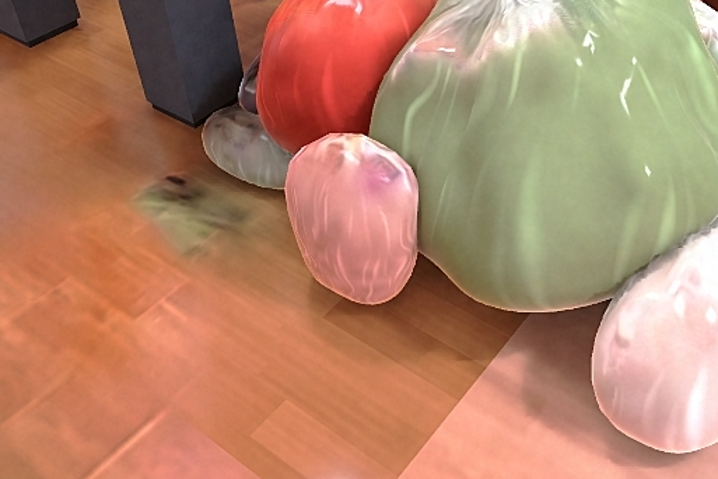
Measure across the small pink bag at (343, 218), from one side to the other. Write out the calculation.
Actual span ≈ 17.6 cm
Opposite edges: (290, 218), (416, 218)
Span in the image = 416 - 290 = 126 px
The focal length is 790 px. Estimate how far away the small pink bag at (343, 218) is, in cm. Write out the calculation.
Distance = focal length * actual span / span in the image = 790 * 17.6 / 126 = 110.3 cm
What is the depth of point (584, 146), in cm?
94.7
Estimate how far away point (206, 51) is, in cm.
144.5
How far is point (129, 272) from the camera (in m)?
1.207
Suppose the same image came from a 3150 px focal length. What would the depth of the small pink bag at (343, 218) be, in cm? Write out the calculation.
Distance = focal length * actual span / span in the image = 3150 * 17.6 / 126 = 440.0 cm
